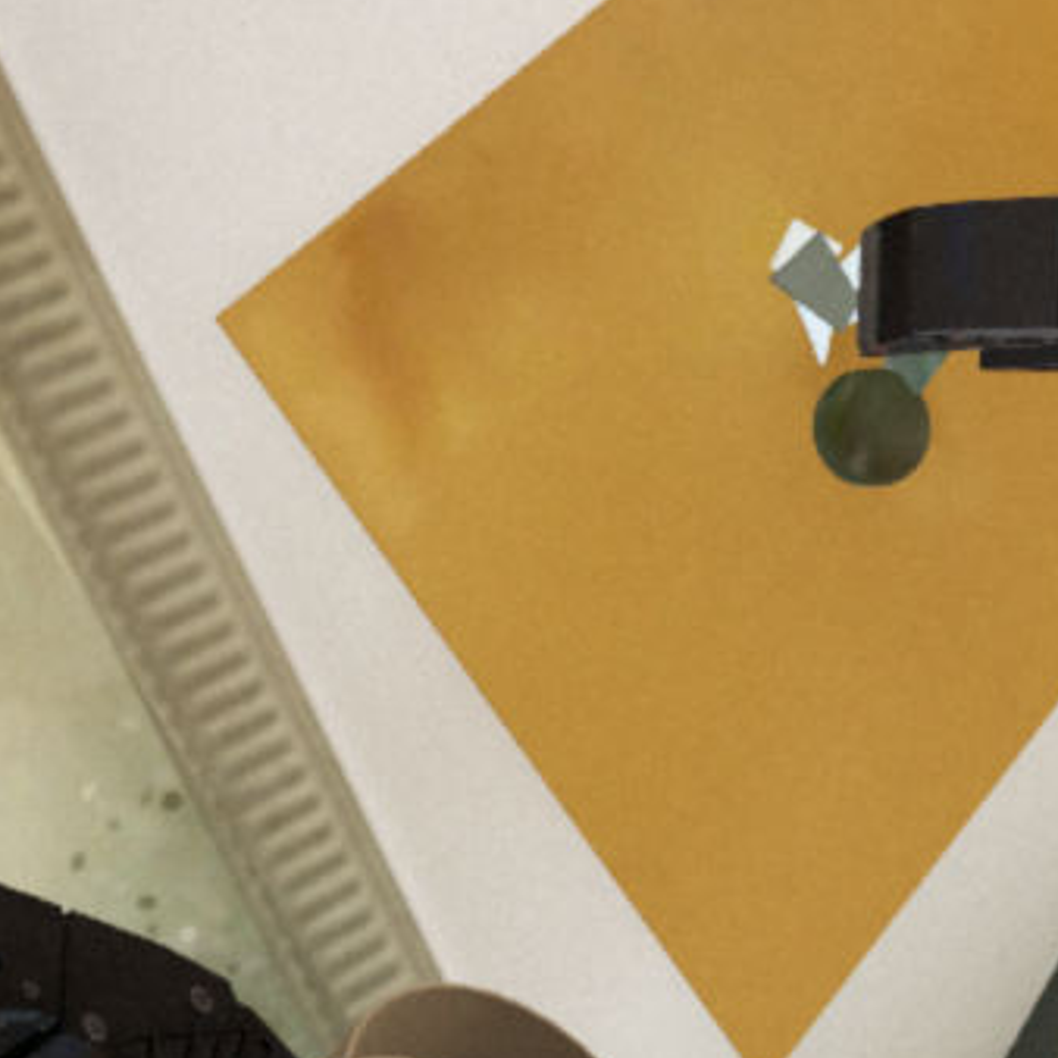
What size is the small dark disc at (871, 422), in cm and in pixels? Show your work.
Actual span ≈ 2.6 cm
Endpoints: (871, 369), (871, 487)
Apparent span = 487 - 369 = 118 px
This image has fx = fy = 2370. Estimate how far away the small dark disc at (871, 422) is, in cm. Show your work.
Distance = focal length × actual span / apparent span = 2370 × 2.6 / 118 = 52.2 cm
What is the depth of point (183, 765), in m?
0.44
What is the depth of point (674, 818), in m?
0.50
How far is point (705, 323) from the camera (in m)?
0.50
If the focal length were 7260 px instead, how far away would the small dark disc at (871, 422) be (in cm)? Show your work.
Distance = focal length × actual span / apparent span = 7260 × 2.6 / 118 = 160.0 cm
